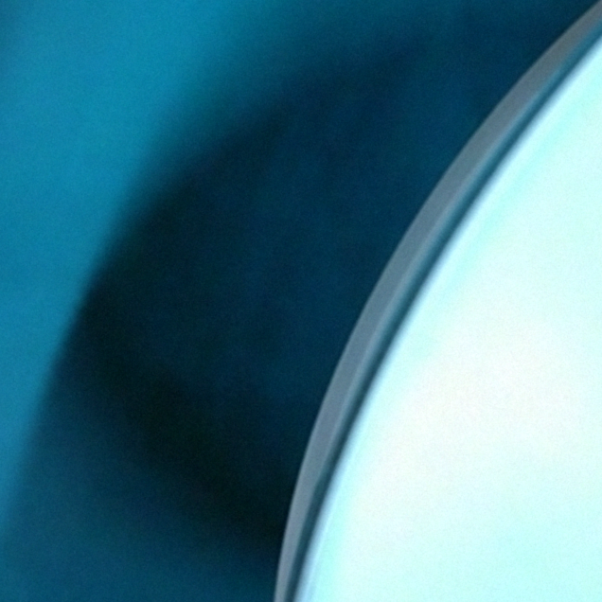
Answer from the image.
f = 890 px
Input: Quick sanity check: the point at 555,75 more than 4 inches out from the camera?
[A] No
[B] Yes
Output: A
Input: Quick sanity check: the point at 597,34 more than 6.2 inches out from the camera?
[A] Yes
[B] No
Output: B
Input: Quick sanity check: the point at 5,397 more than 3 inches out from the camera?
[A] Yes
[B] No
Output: A
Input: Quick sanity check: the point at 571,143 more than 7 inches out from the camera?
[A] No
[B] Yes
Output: A
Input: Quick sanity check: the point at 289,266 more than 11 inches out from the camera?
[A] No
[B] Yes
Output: A
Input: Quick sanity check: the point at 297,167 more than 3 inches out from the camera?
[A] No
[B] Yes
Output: B
